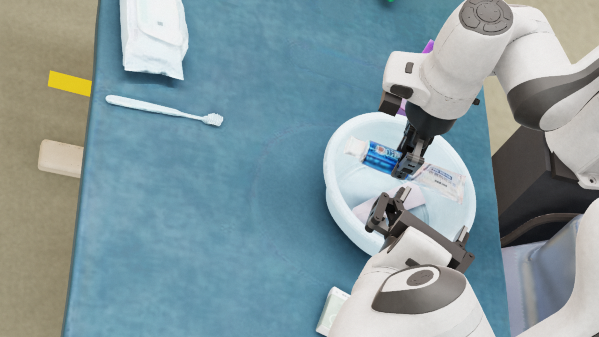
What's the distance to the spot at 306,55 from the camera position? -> The camera is 2.14 m from the spot at 306,55.
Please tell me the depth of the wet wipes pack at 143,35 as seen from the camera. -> Looks like 1.95 m.
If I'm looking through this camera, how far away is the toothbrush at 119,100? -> 1.93 m from the camera.
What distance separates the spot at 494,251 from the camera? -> The spot at 494,251 sits about 2.07 m away.
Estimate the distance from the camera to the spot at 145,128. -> I'd say 1.93 m.
